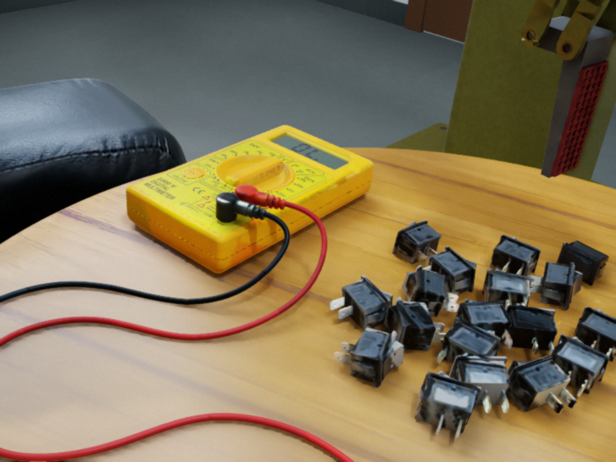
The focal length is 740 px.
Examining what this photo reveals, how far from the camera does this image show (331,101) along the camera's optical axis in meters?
2.055

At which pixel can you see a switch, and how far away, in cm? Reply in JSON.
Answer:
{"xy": [372, 308], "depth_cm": 32.1}

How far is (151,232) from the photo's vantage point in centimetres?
37.3

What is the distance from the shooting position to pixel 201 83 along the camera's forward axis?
6.837ft

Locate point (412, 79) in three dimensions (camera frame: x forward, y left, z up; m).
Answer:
(2.268, -0.319, 0.464)

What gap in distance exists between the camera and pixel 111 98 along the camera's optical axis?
19.12 inches

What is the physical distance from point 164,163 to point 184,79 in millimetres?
1706

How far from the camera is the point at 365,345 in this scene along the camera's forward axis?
0.983 ft

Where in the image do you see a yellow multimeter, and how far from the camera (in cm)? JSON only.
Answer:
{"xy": [208, 222], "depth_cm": 35.0}

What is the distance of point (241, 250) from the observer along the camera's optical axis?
353mm

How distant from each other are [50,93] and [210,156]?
144mm

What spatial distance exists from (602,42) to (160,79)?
1.863m

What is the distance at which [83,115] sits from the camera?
460mm

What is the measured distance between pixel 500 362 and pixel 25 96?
0.343 meters

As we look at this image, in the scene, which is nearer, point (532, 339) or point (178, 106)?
point (532, 339)

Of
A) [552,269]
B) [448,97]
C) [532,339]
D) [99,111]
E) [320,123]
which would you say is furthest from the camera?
[448,97]

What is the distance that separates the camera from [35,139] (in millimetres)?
427

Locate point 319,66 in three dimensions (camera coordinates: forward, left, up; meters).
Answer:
(2.288, -0.036, 0.505)
